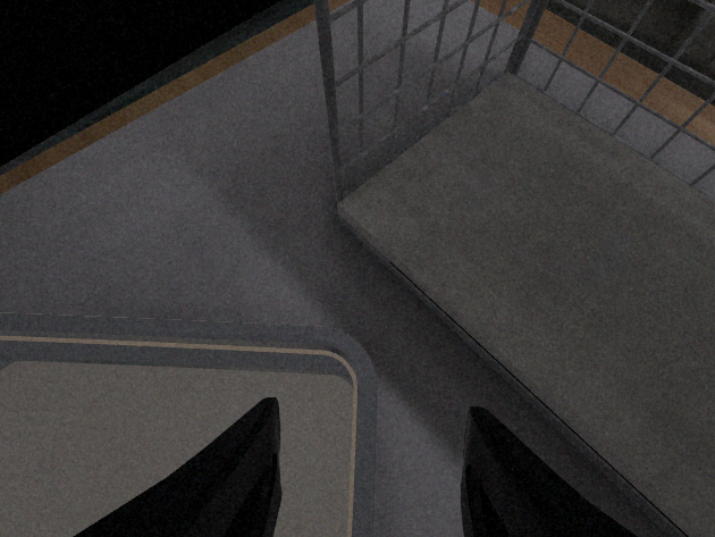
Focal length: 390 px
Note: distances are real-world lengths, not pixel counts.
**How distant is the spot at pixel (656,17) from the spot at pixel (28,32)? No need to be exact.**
Around 163 cm.

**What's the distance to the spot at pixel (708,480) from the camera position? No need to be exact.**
Around 16 cm.

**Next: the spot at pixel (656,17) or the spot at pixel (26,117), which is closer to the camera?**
The spot at pixel (26,117).

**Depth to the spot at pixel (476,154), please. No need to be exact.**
Around 22 cm.

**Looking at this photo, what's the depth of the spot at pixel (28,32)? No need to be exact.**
Around 79 cm.

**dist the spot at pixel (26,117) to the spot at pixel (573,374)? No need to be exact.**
Around 119 cm.

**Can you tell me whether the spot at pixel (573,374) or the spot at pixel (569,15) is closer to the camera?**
The spot at pixel (573,374).

